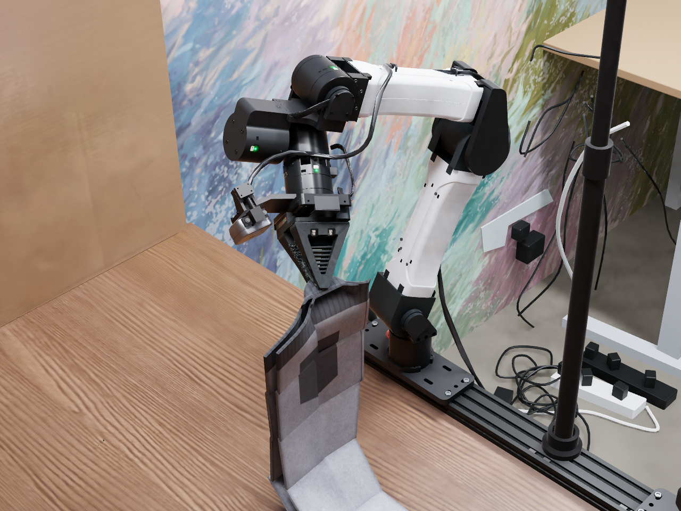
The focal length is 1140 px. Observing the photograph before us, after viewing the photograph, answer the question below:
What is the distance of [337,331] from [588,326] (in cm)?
171.0

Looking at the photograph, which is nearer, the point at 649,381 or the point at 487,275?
the point at 649,381

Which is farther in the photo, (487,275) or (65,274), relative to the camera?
(487,275)

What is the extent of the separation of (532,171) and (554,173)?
0.11m

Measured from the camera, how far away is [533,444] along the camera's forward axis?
154.5cm

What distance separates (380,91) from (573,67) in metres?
1.62

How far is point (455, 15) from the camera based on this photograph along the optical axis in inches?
93.52

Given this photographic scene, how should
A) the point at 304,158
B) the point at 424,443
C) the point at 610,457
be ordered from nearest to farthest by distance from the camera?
the point at 304,158
the point at 424,443
the point at 610,457

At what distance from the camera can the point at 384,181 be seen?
95.68 inches

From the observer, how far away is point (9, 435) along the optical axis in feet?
5.28

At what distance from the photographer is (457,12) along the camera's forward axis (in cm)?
237.6

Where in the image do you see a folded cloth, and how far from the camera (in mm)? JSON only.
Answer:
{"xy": [312, 428], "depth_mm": 1428}

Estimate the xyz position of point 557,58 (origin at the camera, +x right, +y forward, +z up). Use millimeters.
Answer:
(524, 2743, 475)

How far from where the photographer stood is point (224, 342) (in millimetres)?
1767

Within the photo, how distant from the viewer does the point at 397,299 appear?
1.57 m

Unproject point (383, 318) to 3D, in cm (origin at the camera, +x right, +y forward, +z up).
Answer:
(6.1, 159.2, -8.8)

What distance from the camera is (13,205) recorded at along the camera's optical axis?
5.685 ft

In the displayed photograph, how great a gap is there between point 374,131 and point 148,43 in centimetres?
66.2
